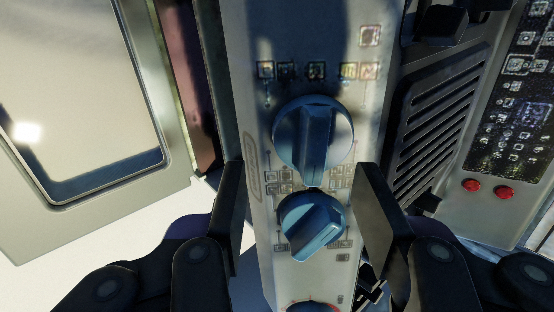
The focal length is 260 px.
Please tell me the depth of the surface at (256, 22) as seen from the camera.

Maybe 10.8 cm.

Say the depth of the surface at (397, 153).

I'd say 15.1 cm.

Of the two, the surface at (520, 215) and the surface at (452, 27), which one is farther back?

The surface at (520, 215) sits farther back.

